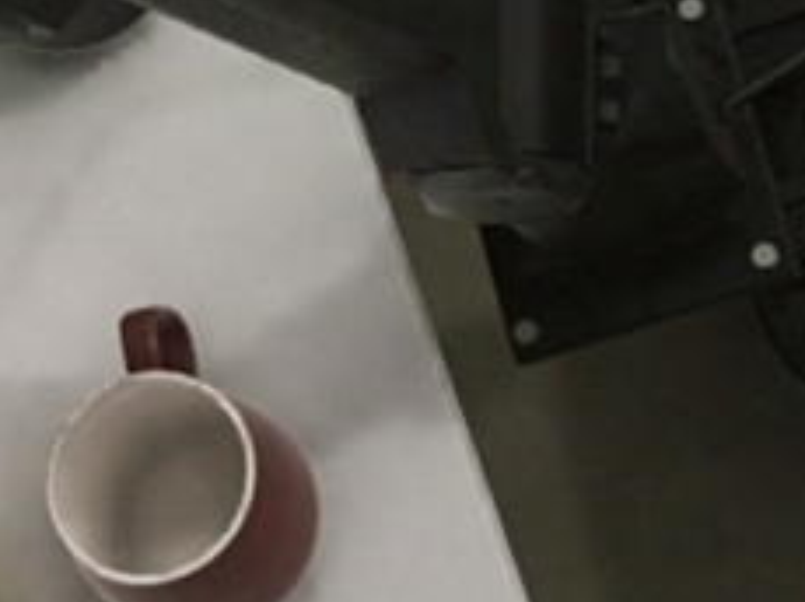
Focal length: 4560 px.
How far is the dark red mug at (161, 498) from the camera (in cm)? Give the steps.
Actual size ≈ 8.9 cm
Edges: (82, 573), (258, 408)
Size in pixels = √((258 − 82)² + (573 − 408)²) = 241 px
Depth = focal length × actual size / size in pixels = 4560 × 8.9 / 241 = 168.4 cm
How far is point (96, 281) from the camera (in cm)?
177.6
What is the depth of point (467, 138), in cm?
156.8
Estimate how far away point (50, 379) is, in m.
1.772
